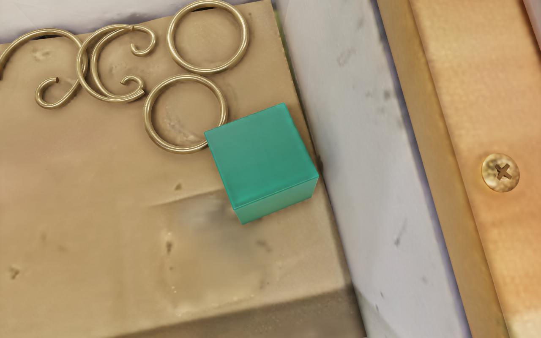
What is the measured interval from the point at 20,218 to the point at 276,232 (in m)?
0.099

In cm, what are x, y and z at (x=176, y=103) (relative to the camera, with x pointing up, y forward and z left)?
(2.8, 16.2, 4.0)

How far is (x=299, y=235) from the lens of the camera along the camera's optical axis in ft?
0.475

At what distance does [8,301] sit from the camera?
0.137m

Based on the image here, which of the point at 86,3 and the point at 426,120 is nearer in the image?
the point at 426,120

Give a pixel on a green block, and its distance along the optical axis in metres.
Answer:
(258, 171), 0.122 metres

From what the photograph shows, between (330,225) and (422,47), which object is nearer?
(422,47)

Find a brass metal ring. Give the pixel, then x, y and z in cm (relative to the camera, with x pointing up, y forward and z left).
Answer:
[170, 41], at (5.5, 16.3, 4.3)

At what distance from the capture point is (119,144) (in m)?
0.158

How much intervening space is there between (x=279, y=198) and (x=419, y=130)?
0.061 m

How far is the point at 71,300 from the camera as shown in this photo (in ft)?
0.452

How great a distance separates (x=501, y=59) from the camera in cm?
7.1

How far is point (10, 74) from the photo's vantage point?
0.162 m

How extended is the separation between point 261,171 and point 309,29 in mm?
53

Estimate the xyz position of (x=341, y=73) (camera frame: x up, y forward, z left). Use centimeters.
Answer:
(2.8, 10.9, -2.1)

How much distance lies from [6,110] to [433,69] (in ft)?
0.548

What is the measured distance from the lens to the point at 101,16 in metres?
0.166

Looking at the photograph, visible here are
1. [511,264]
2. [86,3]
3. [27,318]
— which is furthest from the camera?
[86,3]

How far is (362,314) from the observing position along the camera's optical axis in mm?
136
